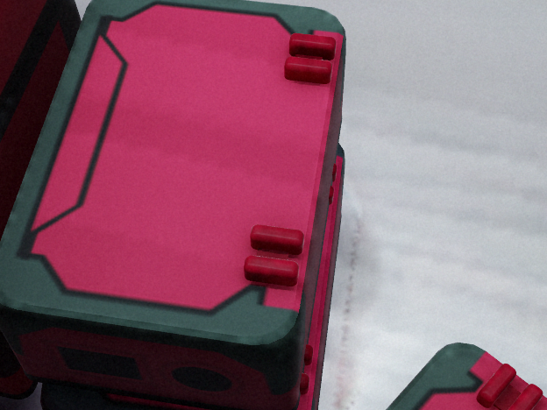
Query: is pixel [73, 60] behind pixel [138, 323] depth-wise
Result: yep
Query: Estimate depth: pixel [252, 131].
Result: Pixel [252, 131] sits about 21.8cm away.
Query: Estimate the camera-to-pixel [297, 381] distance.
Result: It's roughly 21.3cm from the lens.
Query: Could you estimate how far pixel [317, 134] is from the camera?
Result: It's about 21.7cm away.
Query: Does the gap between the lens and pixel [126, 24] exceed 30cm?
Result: nope
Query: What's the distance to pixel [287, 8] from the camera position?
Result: Roughly 24.0cm.
